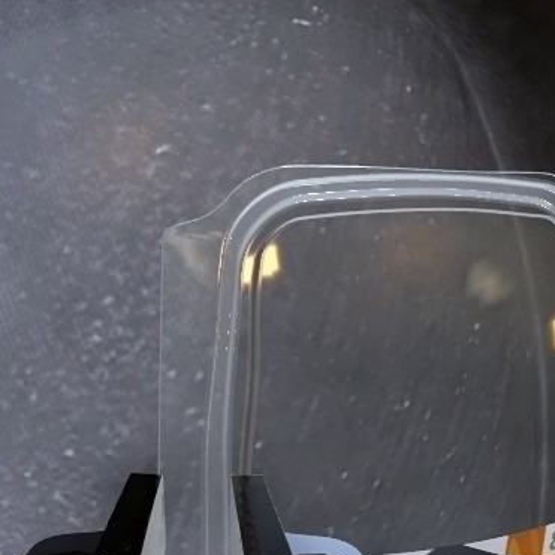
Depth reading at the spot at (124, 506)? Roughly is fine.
Approx. 7 cm
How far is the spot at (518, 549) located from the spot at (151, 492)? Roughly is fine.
Approx. 10 cm
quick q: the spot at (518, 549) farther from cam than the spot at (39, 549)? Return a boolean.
True
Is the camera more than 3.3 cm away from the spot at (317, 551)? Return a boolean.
True
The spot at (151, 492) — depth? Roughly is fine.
Approx. 7 cm
